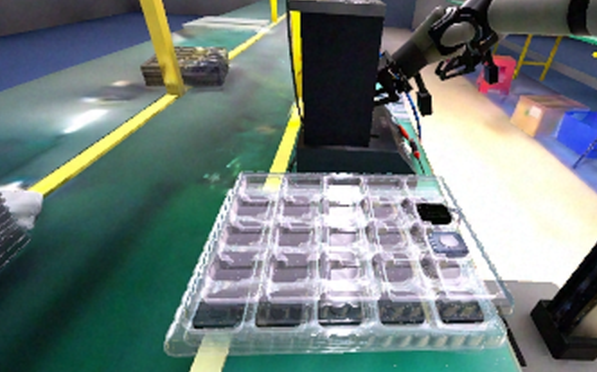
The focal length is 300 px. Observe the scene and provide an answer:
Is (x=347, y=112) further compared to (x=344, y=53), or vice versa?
(x=347, y=112)

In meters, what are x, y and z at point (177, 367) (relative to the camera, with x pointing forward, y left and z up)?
(0.346, 0.127, -0.201)

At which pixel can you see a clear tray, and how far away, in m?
(267, 223), 0.381 m

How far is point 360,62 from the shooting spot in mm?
475

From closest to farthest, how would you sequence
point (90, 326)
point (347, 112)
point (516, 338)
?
point (90, 326)
point (347, 112)
point (516, 338)

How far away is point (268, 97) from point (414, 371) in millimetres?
949

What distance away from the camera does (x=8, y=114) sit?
0.941 metres

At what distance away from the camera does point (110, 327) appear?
39.5 centimetres

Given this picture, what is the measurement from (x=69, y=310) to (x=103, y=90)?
88.0 centimetres

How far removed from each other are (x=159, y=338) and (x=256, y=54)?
149.9 centimetres

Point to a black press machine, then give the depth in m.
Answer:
(367, 141), 0.546 m

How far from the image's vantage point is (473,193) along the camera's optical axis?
5.868 feet

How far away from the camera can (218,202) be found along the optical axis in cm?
59.8

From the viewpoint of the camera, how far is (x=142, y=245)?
0.512m

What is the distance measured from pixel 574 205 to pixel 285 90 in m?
1.890

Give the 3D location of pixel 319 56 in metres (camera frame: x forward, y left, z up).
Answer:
(0.480, -0.041, 0.197)

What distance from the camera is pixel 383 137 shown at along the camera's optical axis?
0.586m

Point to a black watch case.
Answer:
[437,211]

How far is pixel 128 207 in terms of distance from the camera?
59.6 cm

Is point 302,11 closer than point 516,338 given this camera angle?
Yes
